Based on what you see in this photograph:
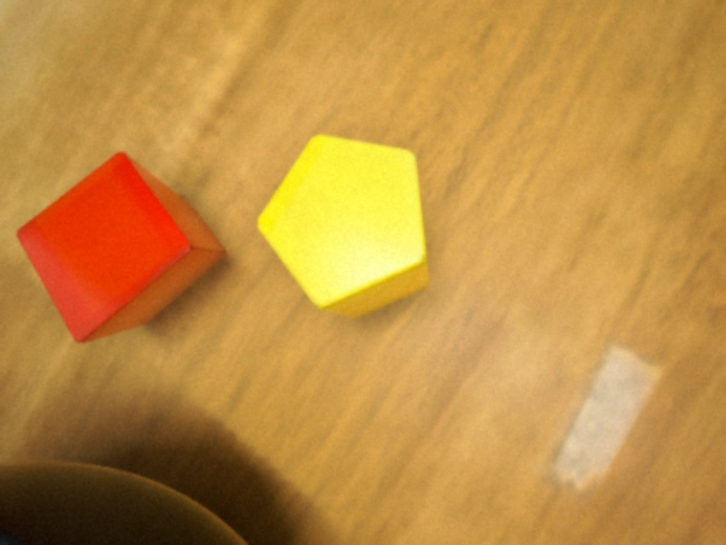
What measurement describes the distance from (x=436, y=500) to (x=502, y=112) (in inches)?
4.82

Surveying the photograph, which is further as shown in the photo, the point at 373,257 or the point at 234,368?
the point at 234,368

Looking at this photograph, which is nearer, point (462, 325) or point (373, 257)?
point (373, 257)

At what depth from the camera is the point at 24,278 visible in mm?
142

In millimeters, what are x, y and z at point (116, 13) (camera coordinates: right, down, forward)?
(-106, -112, 156)

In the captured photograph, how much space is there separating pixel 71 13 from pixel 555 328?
0.234 m

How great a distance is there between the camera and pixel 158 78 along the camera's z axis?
0.480ft

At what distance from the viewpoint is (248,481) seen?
115 mm

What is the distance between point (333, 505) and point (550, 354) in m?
0.079

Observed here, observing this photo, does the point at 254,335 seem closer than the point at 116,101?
Yes

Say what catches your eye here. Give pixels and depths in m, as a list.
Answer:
- yellow block (353, 205): 0.080 m
- red cube (160, 246): 0.098 m

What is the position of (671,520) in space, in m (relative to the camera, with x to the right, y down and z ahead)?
(0.081, 0.065, 0.094)

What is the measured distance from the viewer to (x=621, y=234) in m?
0.108

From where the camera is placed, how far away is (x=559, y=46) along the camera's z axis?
0.120m

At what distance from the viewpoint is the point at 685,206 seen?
10.6 cm

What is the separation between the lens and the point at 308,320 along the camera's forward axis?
120 millimetres

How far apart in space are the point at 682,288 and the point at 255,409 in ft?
0.436

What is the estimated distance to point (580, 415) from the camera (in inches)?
4.01
